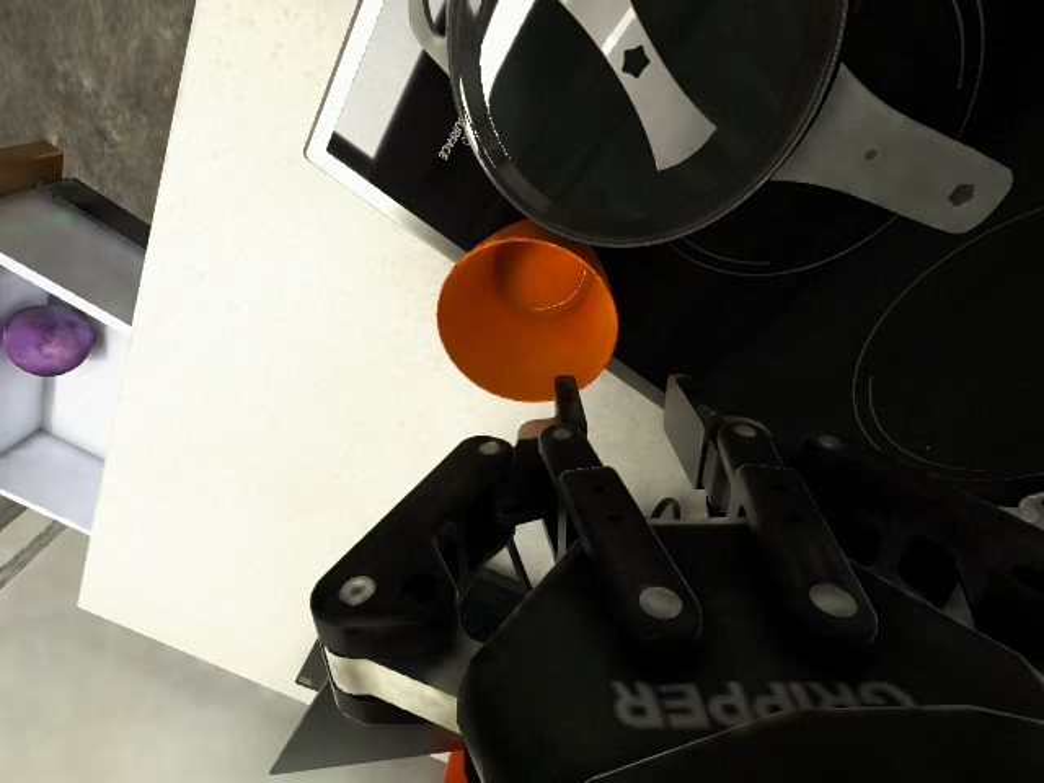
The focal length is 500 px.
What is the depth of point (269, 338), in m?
0.340
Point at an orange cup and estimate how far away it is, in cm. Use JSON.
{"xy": [508, 317], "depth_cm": 27.2}
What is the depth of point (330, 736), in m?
0.491
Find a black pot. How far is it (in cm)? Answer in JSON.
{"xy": [889, 162], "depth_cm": 16.2}
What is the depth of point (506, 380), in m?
0.242
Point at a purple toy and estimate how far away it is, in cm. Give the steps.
Position in the image: (41, 354)
Endpoints: (48, 305), (48, 376)
Span in the image = 376 - 305 = 71 px
Actual span ~ 7.7 cm
Distance from the camera = focal length * actual span / span in the image = 500 * 7.7 / 71 = 54.2 cm
